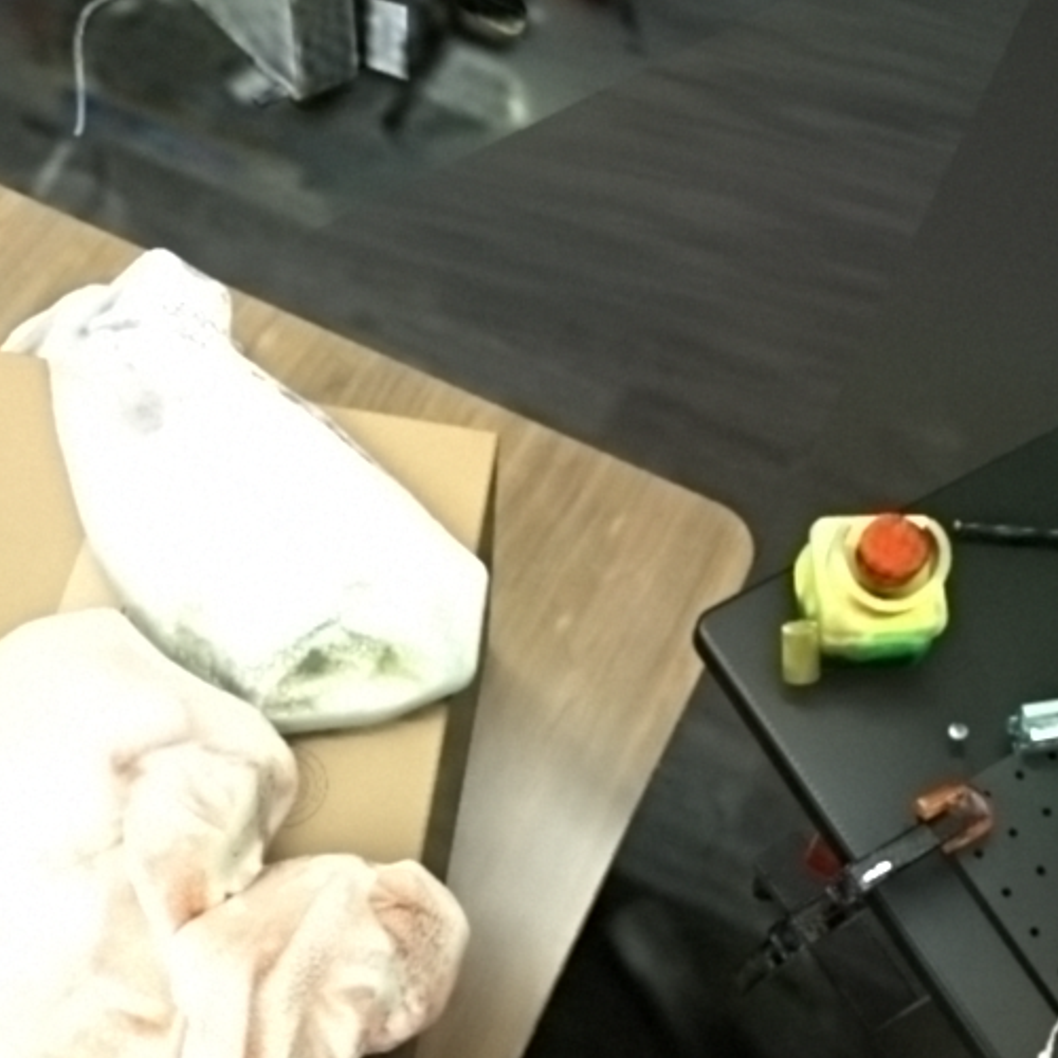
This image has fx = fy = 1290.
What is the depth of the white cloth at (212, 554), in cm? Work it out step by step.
Real size ≈ 15.3 cm
Edges: (136, 626), (344, 431)
Size in pixels = √((344 − 136)² + (626 − 431)²) = 285 px
Distance = focal length × real size / size in pixels = 1290 × 15.3 / 285 = 69.3 cm
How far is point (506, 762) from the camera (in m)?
0.929
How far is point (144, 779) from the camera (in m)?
0.565
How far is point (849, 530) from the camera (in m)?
0.732
